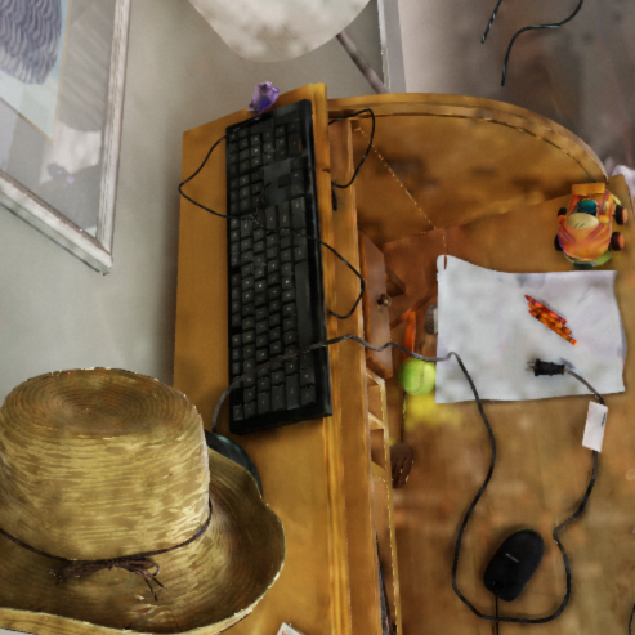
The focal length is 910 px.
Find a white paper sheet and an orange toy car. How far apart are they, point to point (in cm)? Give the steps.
White paper sheet: pixel (490, 354), depth ≈ 143.3 cm
Orange toy car: pixel (591, 246), depth ≈ 136.2 cm
Gap across the image ≈ 21.1 cm
Depth gap = 143.3 − 136.2 = 7.1 cm
Total distance = √(gap across the image² + depth gap²) = √(21.1² + 7.1²) = 22.3 cm
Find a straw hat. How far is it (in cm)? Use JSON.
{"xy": [3, 532], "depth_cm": 69.8}
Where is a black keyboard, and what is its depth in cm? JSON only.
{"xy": [263, 332], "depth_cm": 112.3}
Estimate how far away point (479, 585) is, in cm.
131.1
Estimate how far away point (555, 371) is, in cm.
135.0
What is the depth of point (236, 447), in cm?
109.6
